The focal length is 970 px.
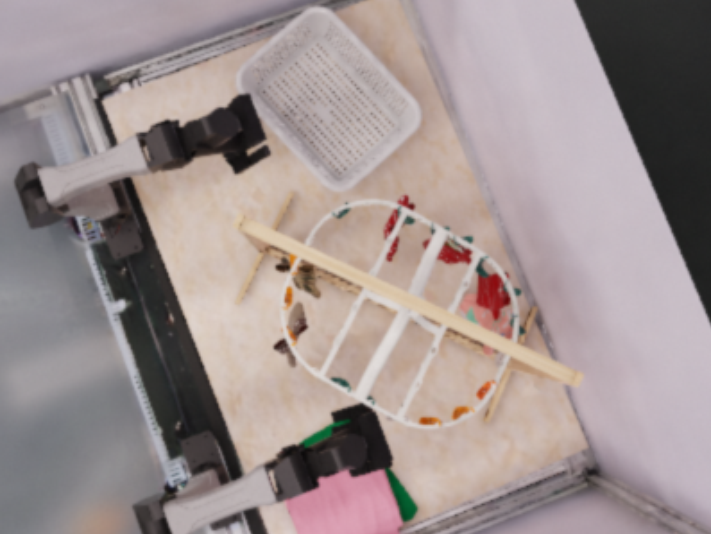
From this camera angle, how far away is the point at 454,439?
6.975 feet

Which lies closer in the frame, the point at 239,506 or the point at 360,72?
the point at 239,506

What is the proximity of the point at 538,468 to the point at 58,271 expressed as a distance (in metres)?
1.122

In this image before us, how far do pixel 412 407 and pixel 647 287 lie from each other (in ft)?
2.731

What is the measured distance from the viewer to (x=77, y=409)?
2103mm

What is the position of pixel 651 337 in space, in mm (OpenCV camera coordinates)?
(445, 106, 1471)

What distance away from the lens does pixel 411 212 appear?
170.2cm

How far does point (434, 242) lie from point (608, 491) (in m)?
0.722

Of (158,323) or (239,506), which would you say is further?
(158,323)

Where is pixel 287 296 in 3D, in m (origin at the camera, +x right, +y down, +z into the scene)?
(-0.117, 0.050, 1.686)

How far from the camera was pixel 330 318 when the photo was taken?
2.135m

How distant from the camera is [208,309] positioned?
6.982 ft

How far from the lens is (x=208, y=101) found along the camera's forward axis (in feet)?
7.079

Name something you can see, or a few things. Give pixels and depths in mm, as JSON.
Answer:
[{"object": "wooden rack", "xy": [557, 373], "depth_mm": 1541}, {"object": "white hanger", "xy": [359, 393], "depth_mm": 1639}, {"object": "white plastic basket", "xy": [312, 162], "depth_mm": 2066}]

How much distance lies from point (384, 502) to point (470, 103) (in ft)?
2.819

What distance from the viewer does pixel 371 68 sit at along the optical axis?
6.857ft

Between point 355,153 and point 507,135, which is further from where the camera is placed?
point 355,153

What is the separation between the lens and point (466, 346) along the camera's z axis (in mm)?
2124
